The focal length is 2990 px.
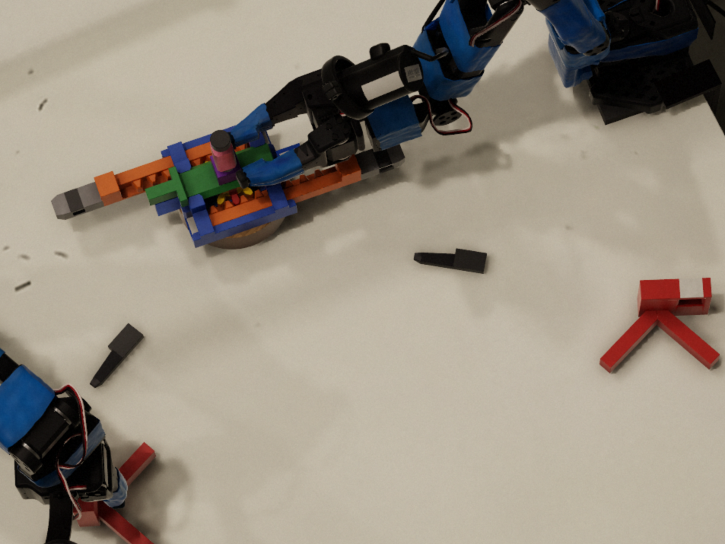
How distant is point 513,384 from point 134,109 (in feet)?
1.272

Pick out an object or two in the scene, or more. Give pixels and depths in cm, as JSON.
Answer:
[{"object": "rack", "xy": [125, 182], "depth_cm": 237.2}, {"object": "brown disc", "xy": [240, 239], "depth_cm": 237.5}, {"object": "wedge", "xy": [119, 350], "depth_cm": 236.2}]

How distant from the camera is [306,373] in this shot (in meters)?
2.357

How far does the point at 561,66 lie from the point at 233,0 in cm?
28.6

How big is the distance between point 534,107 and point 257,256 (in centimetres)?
25.7

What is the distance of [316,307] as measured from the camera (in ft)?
7.794

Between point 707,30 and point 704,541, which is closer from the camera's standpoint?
point 704,541

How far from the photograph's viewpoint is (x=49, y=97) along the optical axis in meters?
2.446

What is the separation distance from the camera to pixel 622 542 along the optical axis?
2301 mm

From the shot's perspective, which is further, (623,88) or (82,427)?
(623,88)

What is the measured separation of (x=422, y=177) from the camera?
2411 millimetres

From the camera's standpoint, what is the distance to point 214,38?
2.460 meters

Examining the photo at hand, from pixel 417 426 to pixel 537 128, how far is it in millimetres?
271

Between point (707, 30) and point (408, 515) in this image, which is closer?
point (408, 515)

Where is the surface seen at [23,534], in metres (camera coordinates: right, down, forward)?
(-0.263, 0.204, 2.319)

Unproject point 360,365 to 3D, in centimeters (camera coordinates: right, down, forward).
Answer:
(-0.2, 7.4, 235.8)

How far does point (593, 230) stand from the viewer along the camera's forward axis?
239.1 centimetres

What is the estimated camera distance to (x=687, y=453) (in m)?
2.324
